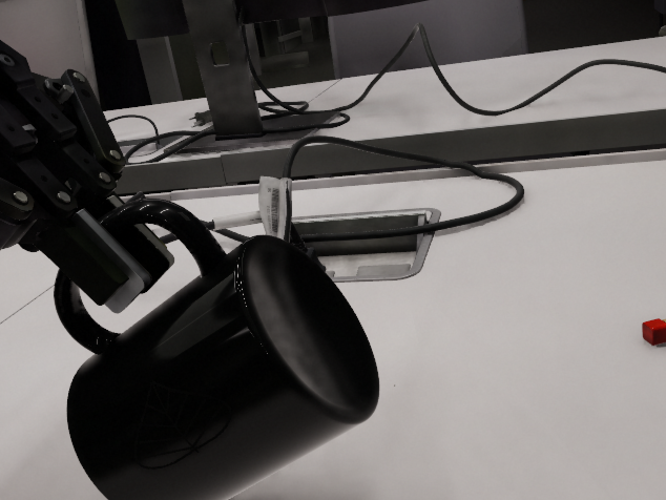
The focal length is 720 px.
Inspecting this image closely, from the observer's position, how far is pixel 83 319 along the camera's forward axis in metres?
0.29

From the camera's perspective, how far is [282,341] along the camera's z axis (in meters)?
0.25

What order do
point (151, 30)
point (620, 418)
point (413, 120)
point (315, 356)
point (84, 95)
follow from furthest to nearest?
point (151, 30)
point (413, 120)
point (620, 418)
point (84, 95)
point (315, 356)

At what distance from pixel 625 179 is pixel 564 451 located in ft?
1.32

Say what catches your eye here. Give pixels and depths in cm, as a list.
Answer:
- cup (231, 374): 24.3 cm

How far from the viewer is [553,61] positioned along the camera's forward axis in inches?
52.64

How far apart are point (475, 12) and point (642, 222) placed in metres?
1.39

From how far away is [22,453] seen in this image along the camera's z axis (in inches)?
15.64

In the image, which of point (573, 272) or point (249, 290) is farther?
point (573, 272)

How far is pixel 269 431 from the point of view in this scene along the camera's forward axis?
0.817 feet

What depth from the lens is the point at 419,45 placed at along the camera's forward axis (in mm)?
1858

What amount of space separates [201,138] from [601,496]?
90.2 cm

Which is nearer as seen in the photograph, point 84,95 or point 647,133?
point 84,95

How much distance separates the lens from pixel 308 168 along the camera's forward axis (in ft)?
3.16

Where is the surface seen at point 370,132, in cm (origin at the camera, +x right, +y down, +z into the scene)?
(5.2, -16.5, 102.2)

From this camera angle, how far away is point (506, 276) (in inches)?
20.19

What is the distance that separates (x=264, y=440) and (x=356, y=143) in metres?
0.49

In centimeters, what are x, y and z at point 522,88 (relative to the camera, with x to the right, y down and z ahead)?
(29.6, -25.2, 114.1)
